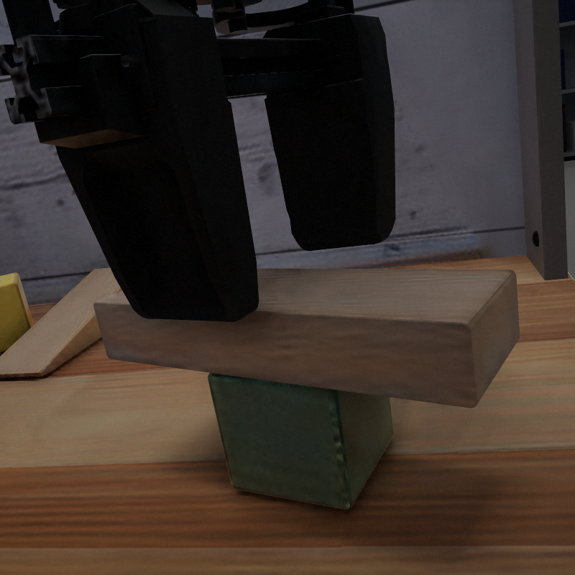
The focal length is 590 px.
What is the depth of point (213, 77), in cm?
9.0
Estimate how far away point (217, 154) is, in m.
0.091
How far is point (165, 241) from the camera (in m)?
0.107
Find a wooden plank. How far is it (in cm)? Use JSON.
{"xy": [305, 329], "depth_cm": 10.7}
